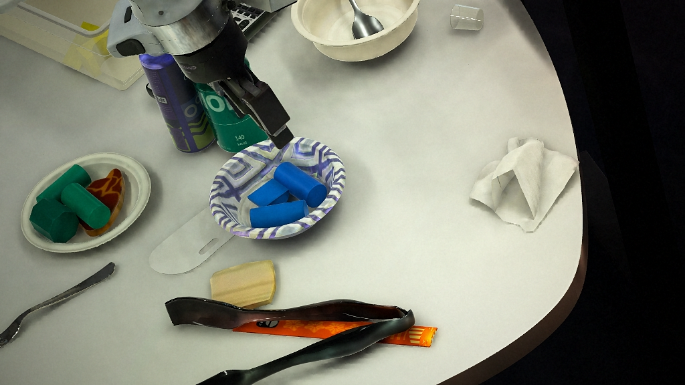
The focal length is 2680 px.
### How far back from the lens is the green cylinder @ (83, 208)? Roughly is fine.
It's about 2.9m away.

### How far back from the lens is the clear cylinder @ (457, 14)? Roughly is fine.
It's about 3.0m away.

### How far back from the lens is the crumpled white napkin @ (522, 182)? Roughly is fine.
It's about 2.8m away.

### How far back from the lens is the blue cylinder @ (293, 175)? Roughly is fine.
It's about 2.9m away.

